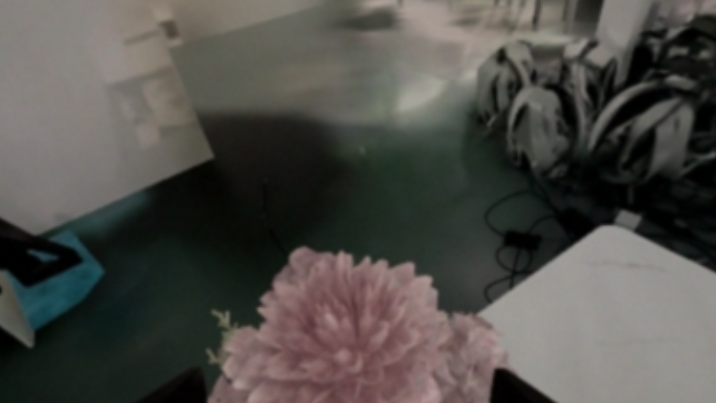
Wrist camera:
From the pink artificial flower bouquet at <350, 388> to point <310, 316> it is 1.0 in.
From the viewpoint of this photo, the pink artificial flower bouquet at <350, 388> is 4.2 in away.
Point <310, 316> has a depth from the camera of 4.6 in.
